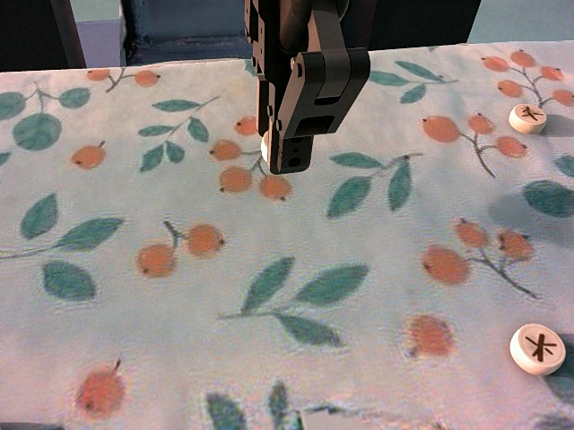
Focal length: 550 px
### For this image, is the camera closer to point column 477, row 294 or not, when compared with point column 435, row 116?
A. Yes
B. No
A

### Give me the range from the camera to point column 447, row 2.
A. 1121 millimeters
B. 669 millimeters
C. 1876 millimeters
B

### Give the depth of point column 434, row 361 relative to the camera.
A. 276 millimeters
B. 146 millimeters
A

